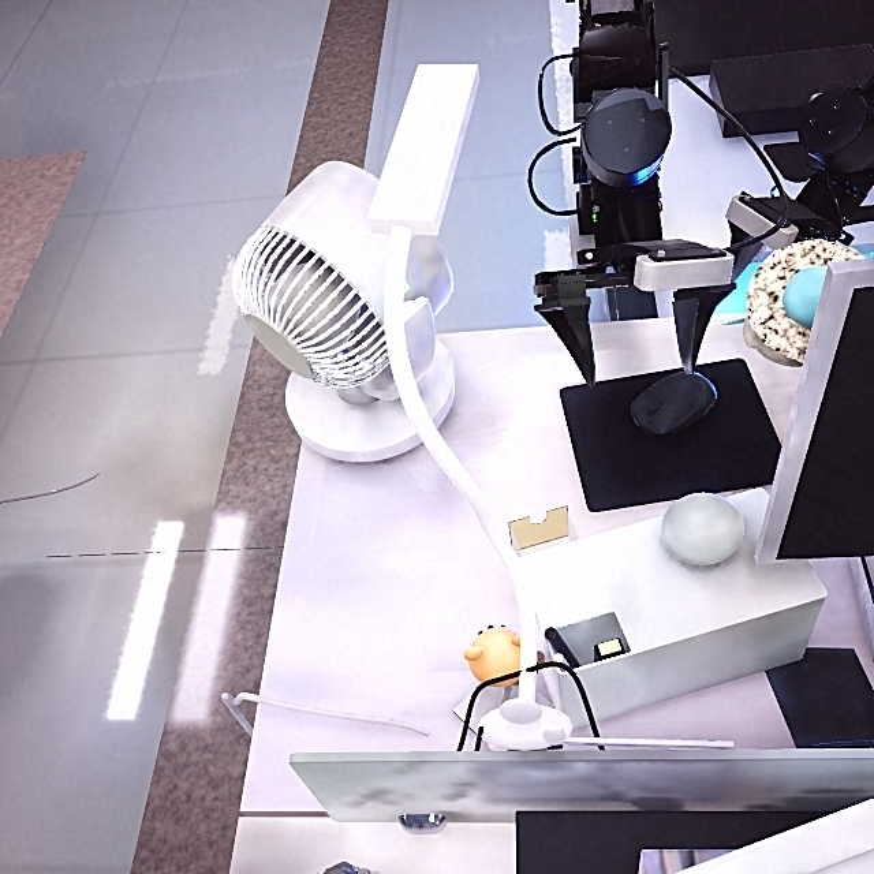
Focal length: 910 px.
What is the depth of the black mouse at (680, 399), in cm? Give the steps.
Real size ≈ 9.5 cm
Edge pixels: (635, 422), (712, 383)
Size in pixels = √((712 - 635)² + (422 - 383)²) = 86 px
Distance from the camera = focal length × real size / size in pixels = 910 × 9.5 / 86 = 100.5 cm
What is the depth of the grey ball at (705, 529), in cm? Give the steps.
Real size ≈ 6.7 cm
Edge pixels: (660, 529), (744, 529)
Size in pixels = 744 - 660 = 84 px
Distance from the camera = focal length × real size / size in pixels = 910 × 6.7 / 84 = 72.6 cm
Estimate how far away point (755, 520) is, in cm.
79.4
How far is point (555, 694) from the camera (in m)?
0.800
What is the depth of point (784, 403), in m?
1.015
